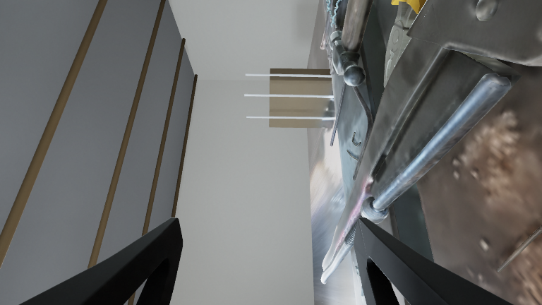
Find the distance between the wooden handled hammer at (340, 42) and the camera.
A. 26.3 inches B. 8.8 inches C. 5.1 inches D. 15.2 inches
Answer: D. 15.2 inches
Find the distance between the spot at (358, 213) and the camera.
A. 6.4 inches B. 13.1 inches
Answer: B. 13.1 inches
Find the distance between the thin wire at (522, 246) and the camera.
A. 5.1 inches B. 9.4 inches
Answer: A. 5.1 inches
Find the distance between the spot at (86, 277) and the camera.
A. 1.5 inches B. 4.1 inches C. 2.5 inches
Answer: C. 2.5 inches
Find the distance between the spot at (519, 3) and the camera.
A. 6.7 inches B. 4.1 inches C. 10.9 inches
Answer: B. 4.1 inches
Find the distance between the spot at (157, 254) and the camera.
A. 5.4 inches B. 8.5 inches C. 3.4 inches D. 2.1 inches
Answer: C. 3.4 inches
